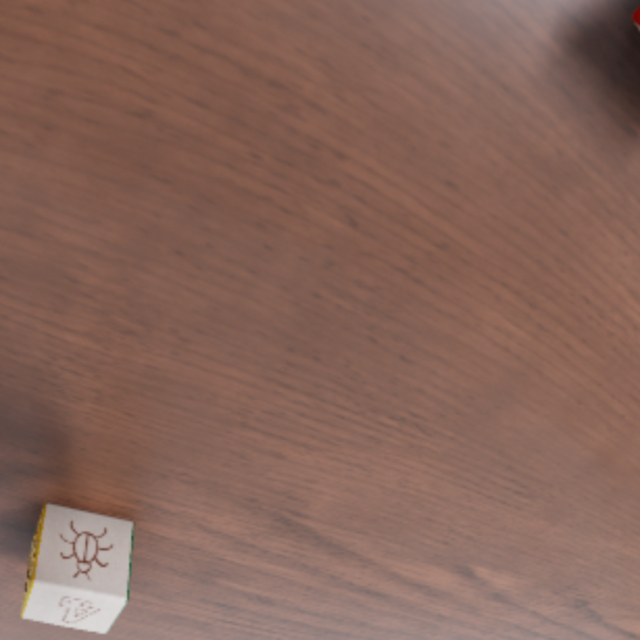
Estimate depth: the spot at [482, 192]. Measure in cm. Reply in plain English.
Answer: It's 13.2 cm away.
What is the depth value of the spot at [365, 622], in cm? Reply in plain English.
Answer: Depth: 27.0 cm.
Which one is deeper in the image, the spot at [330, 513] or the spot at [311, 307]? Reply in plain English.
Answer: The more distant is the spot at [330, 513].
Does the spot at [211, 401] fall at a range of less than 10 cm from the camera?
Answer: No.
